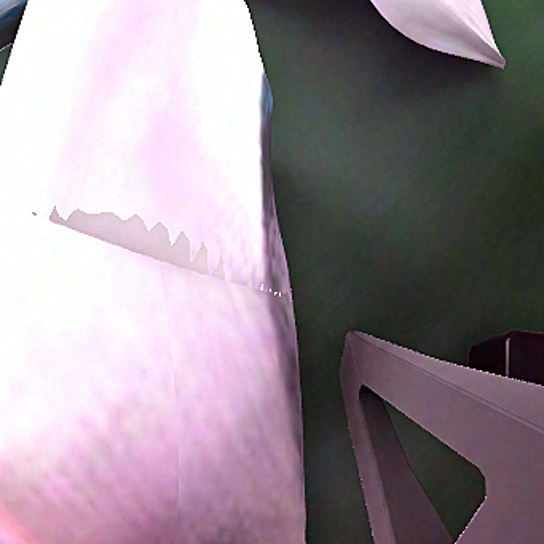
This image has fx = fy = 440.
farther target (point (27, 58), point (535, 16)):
point (535, 16)
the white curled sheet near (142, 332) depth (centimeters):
7.6
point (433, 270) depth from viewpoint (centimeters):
14.4
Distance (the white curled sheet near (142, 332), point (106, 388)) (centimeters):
1.3
